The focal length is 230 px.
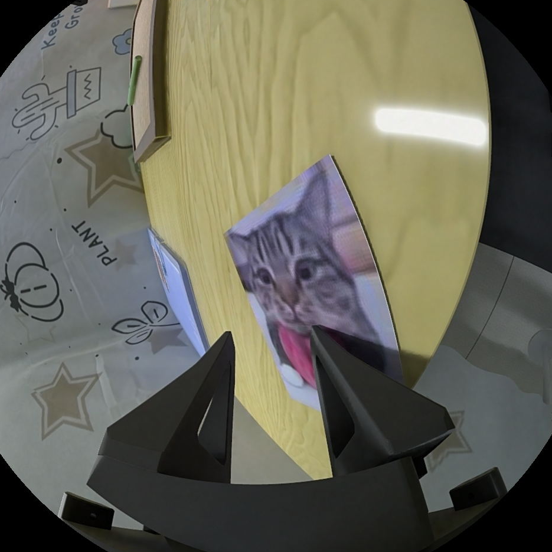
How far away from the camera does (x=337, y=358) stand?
2.85 inches

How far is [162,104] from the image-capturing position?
0.171m

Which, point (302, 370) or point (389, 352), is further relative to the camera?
point (302, 370)

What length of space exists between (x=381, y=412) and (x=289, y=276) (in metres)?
0.079

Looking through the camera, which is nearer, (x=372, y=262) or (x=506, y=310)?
(x=372, y=262)

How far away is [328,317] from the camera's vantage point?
100 mm

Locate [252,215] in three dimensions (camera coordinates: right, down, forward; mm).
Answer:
(-12, -33, 119)

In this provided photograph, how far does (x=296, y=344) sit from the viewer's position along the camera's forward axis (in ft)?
0.428

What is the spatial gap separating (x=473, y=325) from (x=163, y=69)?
103.3 cm

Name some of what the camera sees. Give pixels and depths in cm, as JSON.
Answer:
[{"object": "cork board", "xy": [152, 70], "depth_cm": 14.4}, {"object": "light blue file folder", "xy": [166, 254], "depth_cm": 35.1}]

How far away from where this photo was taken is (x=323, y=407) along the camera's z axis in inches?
3.40

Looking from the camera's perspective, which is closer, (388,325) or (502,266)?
(388,325)

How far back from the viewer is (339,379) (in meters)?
0.065

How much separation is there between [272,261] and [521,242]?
1.789 ft

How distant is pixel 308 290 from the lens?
0.344 feet

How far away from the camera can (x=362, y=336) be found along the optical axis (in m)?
0.086

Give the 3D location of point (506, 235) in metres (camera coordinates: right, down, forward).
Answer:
(0.493, -0.077, 0.299)

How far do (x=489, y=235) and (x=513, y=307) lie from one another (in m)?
0.390
